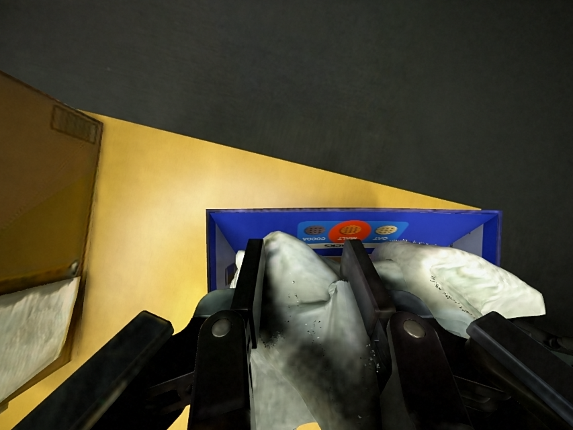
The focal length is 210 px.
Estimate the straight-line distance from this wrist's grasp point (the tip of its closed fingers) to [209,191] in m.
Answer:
0.36

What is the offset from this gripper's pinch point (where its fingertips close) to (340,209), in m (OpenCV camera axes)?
(0.038, -0.024, 0.078)

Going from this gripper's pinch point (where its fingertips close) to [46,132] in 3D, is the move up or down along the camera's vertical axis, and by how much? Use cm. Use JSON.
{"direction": "up", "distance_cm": 14.4}

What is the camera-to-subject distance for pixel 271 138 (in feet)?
3.77

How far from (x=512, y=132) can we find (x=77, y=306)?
1.88 metres

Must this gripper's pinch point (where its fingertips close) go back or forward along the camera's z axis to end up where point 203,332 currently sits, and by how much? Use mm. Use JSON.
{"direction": "back", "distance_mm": 47}

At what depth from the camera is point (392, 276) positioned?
10.6 cm

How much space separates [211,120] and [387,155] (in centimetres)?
96.9

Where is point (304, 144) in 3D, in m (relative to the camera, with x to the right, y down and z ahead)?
(0.099, -0.379, 1.147)

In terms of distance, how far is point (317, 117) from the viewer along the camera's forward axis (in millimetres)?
1146

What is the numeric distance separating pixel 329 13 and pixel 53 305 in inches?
62.83

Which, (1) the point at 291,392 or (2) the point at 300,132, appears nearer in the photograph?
(1) the point at 291,392

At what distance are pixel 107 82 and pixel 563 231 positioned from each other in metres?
2.60

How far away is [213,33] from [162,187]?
3.919ft

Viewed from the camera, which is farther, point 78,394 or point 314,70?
point 314,70

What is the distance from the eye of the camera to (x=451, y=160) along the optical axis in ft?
3.74

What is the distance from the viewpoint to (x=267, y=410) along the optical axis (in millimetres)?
87

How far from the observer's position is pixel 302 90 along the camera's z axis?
45.11 inches

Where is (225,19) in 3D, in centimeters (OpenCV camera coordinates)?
(-33.1, -105.7, 114.8)

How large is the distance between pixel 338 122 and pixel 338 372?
1240 millimetres

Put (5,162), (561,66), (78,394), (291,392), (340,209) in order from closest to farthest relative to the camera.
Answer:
(78,394)
(291,392)
(340,209)
(5,162)
(561,66)

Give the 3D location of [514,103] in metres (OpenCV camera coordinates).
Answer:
(1.230, -0.601, 1.137)

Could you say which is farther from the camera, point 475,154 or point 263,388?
point 475,154

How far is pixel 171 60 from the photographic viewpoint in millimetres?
1151

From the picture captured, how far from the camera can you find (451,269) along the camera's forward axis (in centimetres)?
9.9

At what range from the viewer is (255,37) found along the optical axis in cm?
114.7

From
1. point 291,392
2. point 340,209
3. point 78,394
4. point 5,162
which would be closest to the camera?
point 78,394
